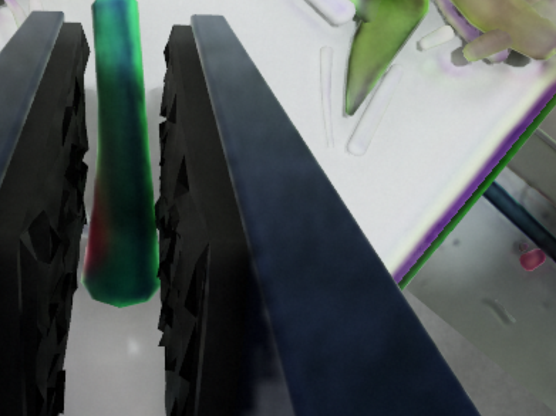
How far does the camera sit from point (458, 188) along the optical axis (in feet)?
0.487

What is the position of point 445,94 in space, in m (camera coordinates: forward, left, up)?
(0.149, -0.029, 0.020)

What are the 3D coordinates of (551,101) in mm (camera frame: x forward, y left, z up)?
(153, -47, 19)

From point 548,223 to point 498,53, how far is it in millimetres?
924

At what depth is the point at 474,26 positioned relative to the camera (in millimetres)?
147

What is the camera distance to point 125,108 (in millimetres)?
93

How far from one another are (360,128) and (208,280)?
10.6 centimetres

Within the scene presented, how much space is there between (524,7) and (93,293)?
0.092m

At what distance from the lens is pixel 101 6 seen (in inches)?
3.68

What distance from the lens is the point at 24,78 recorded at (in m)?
0.059

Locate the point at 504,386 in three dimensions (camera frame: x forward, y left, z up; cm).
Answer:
(60.3, -15.7, -12.9)

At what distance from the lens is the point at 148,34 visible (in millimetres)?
139

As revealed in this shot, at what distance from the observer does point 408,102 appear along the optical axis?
0.148 meters

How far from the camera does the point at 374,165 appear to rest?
146mm

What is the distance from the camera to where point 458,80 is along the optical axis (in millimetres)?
150
